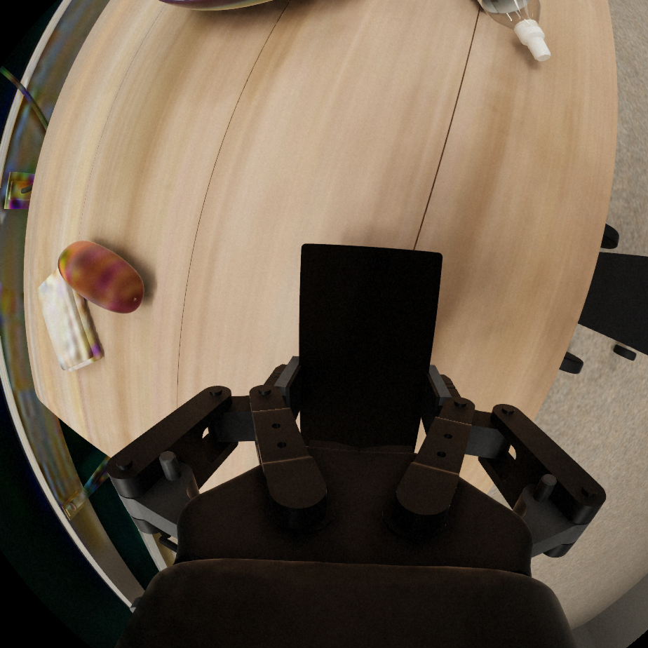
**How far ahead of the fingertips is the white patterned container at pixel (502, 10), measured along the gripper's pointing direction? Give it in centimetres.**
about 3.0 centimetres

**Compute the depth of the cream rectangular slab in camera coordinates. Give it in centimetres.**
about 19.2 centimetres

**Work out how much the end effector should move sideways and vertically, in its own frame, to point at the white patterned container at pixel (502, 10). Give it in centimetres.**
right 10.3 centimetres and up 25.6 centimetres

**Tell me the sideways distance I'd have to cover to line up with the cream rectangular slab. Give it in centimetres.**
left 28.1 centimetres

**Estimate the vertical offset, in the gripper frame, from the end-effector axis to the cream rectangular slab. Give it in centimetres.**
up 1.0 centimetres

